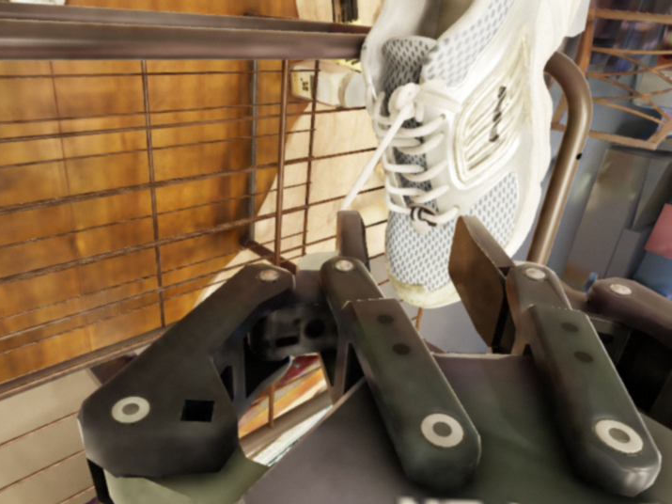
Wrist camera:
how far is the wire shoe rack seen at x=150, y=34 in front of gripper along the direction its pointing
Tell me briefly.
8.8 cm or so.
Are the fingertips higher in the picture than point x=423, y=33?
No.
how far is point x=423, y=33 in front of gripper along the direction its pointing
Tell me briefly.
20.2 cm or so.
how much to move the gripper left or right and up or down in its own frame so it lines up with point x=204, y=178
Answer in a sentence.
The gripper should go 9.0 cm to the left and 1.5 cm down.
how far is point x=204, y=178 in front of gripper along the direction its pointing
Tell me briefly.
11.2 cm or so.
